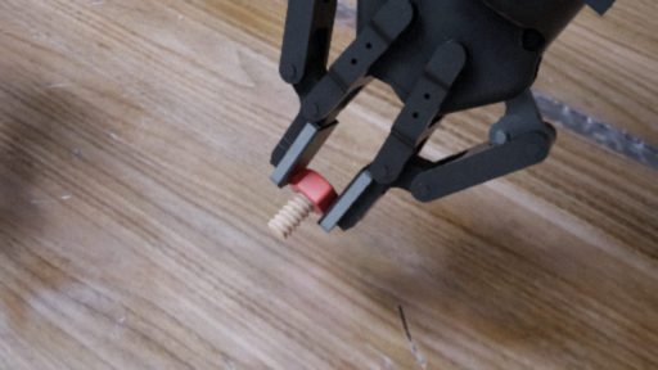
Operator: For this image, determine the depth of pixel (x=36, y=75). Give it in cm. A rough figure will do. Answer in JSON.
Robot: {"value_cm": 47}
Operator: Depth check: is pixel (x=396, y=23) in front of the red screw near (x=315, y=193) from the camera's point of view? Answer in JSON.
Robot: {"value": true}
Operator: Depth-wise, pixel (x=557, y=16) or pixel (x=66, y=247): which comes first? Answer in JSON.
Robot: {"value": "pixel (x=557, y=16)"}
